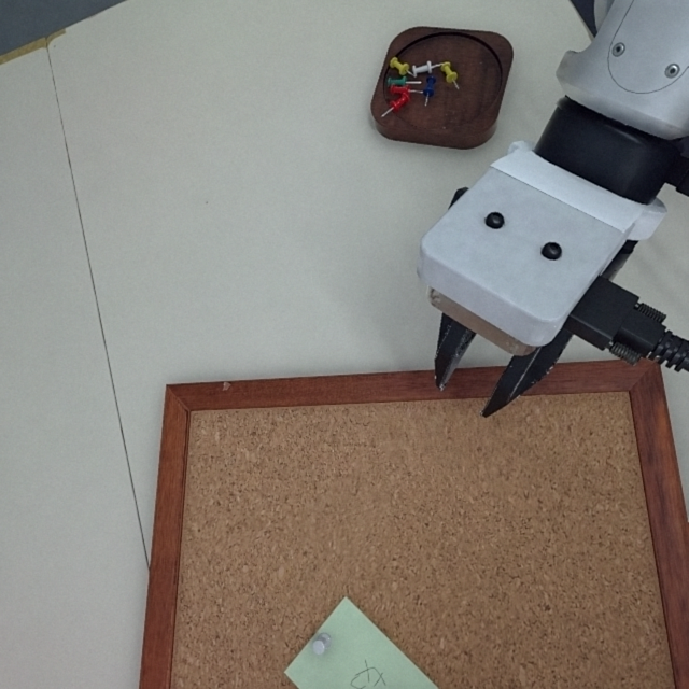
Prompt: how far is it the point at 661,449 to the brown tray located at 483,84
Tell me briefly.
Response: approx 10.4 in

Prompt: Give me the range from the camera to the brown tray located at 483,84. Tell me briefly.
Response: Its depth is about 15.7 in.

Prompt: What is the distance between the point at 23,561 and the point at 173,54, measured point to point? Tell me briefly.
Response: ~15.9 in

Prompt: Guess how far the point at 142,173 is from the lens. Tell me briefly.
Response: Maybe 17.6 in.

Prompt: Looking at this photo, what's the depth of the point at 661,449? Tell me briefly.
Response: It's roughly 12.0 in from the lens.

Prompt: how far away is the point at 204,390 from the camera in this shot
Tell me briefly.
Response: Somewhere near 14.3 in.

